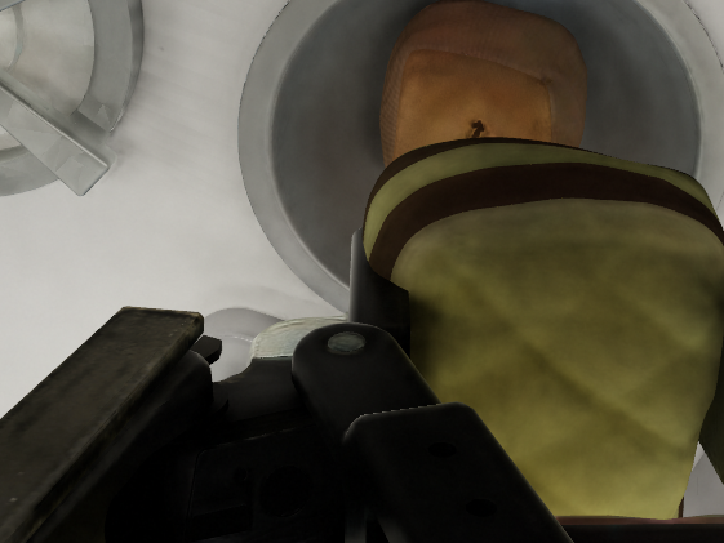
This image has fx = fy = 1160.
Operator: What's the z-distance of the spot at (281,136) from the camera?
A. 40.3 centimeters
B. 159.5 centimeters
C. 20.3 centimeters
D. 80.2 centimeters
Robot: A
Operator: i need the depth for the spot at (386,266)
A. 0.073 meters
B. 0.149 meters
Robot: B
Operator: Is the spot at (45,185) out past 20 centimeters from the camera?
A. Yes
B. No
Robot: A
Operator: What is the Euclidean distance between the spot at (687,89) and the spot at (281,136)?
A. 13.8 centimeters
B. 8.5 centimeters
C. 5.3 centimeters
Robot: A
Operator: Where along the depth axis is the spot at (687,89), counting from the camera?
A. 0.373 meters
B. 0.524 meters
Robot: A
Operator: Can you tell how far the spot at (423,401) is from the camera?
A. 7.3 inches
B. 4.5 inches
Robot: B
